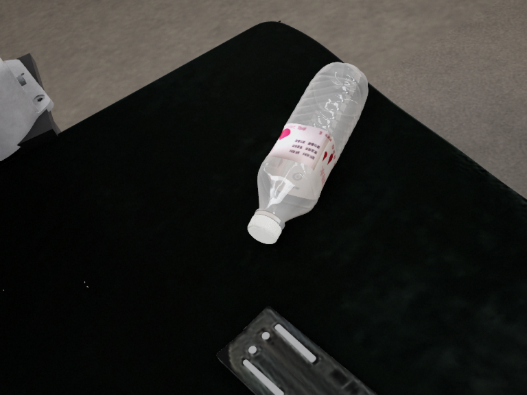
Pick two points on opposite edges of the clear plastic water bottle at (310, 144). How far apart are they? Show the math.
Physical size ~ 6.6 cm
Opposite edges: (282, 130), (338, 158)
Size in pixels = sqrt((338 - 282)**2 + (158 - 130)**2) = 63 px
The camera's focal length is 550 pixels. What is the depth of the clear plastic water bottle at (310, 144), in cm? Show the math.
Distance from the camera = focal length * physical size / size in pixels = 550 * 6.6 / 63 = 57.6 cm
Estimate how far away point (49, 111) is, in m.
0.760
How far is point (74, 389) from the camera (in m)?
0.497
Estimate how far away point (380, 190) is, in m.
0.567
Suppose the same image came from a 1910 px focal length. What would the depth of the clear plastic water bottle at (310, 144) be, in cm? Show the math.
Distance from the camera = focal length * physical size / size in pixels = 1910 * 6.6 / 63 = 200.1 cm
